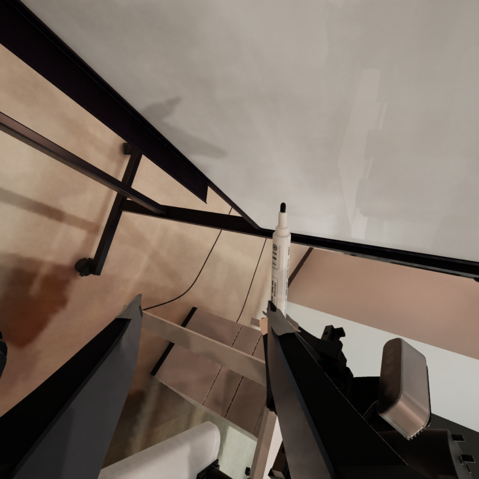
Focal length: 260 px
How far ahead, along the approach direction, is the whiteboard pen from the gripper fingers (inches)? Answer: ~3.6 inches
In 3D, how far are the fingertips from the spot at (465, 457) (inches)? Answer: ~11.6 inches
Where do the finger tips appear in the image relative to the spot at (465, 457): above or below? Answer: above
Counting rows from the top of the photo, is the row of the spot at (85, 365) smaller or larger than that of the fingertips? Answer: larger
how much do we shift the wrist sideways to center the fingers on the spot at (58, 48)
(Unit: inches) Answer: 5.5 inches left
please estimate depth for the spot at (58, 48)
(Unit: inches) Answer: ~9.1 inches
